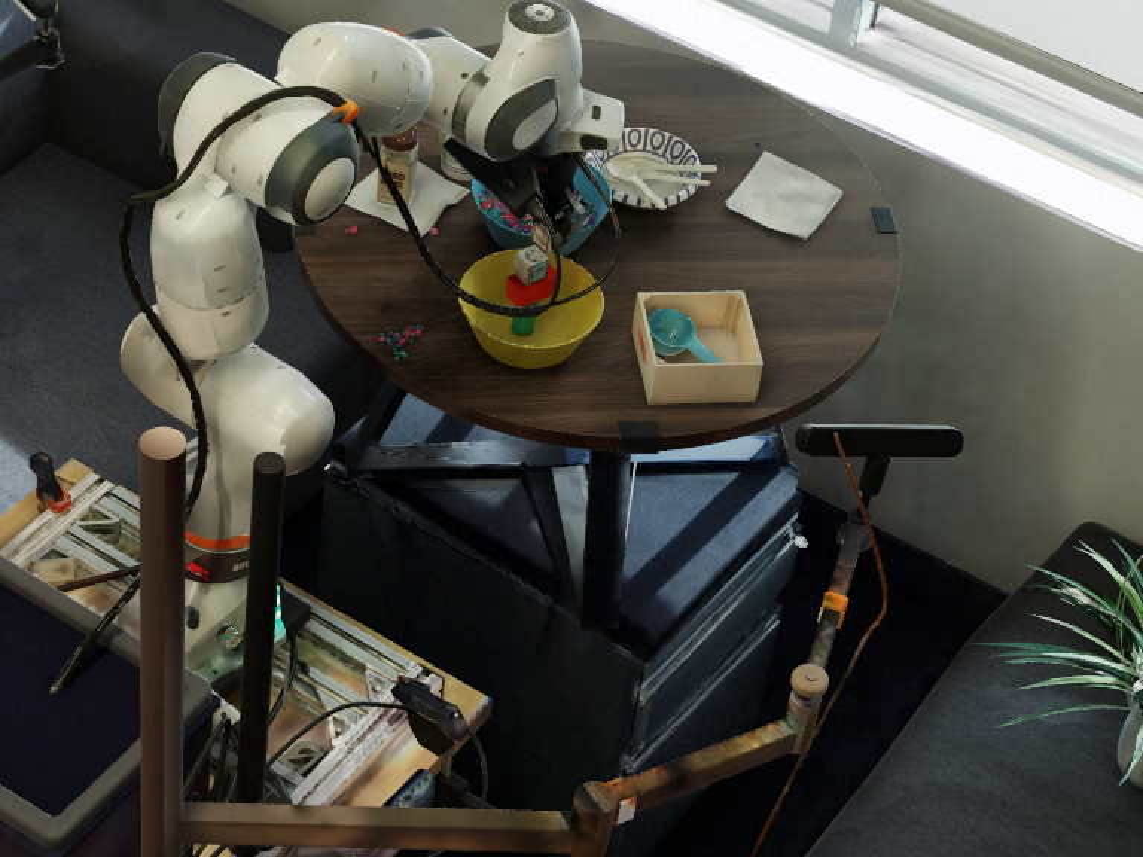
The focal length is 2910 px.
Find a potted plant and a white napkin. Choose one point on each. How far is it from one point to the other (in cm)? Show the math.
Potted plant: pixel (1133, 731), depth ≈ 390.7 cm
White napkin: pixel (792, 201), depth ≈ 375.2 cm
Gap across the image ≈ 84.2 cm
Depth gap = 390.7 - 375.2 = 15.5 cm
Total distance = sqrt(gap across the image^2 + depth gap^2) = sqrt(84.2^2 + 15.5^2) = 85.6 cm
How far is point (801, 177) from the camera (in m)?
3.79
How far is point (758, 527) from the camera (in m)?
4.00
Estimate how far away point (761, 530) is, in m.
4.02
